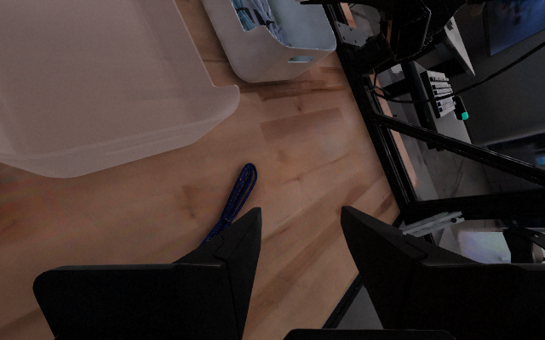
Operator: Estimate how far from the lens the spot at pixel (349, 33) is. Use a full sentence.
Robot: Looking through the camera, the spot at pixel (349, 33) is about 45.5 centimetres away.
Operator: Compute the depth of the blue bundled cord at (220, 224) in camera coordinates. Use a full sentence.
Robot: In this image, the depth of the blue bundled cord at (220, 224) is roughly 19.7 centimetres.
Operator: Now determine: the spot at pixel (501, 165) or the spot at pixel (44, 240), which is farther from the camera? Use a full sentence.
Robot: Of the spot at pixel (501, 165) and the spot at pixel (44, 240), the one farther from the camera is the spot at pixel (501, 165).
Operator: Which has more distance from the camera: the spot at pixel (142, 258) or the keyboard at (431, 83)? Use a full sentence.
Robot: Of the keyboard at (431, 83) and the spot at pixel (142, 258), the camera is farther from the keyboard at (431, 83).
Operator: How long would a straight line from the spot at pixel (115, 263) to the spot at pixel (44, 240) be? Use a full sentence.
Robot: The vector from the spot at pixel (115, 263) to the spot at pixel (44, 240) has a length of 4.4 centimetres.
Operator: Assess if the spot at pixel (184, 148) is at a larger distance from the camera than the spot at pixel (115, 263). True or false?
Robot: true
